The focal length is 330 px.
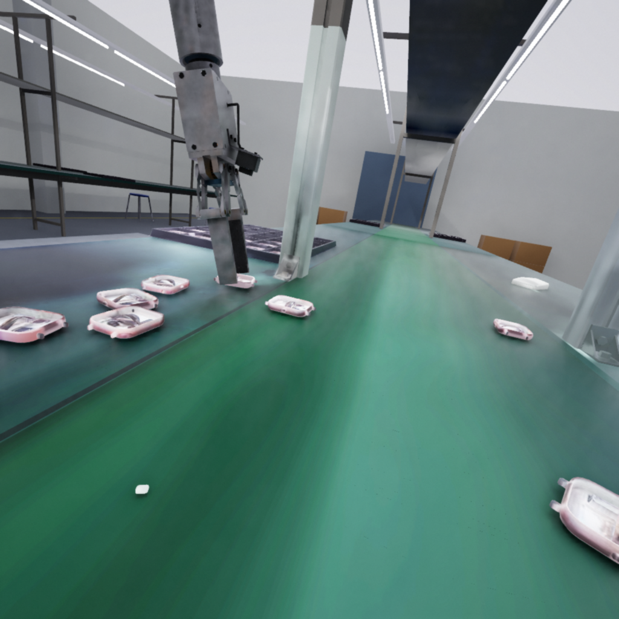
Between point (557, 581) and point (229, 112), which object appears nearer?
point (557, 581)

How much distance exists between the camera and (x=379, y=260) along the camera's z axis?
882 millimetres

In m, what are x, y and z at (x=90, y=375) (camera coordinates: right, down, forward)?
(-0.132, 0.040, 0.196)

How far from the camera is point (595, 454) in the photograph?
0.202 m

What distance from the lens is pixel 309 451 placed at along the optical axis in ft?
0.543

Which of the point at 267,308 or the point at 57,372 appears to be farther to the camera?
the point at 267,308

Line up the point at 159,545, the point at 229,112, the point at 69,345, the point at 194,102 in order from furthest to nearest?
the point at 229,112, the point at 194,102, the point at 69,345, the point at 159,545

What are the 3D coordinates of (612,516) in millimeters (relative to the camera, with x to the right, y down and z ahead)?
(141, 96, 152)

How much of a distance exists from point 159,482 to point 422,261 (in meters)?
1.010

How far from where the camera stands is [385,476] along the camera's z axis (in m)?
0.158

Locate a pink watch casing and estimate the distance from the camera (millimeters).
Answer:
[28,320], 239 millimeters

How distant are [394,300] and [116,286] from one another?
1.193ft

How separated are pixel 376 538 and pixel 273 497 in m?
0.044

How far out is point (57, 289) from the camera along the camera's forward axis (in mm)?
317

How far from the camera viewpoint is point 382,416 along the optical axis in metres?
0.204

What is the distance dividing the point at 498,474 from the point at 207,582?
148 millimetres

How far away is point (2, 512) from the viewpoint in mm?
114

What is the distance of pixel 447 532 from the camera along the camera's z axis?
135mm
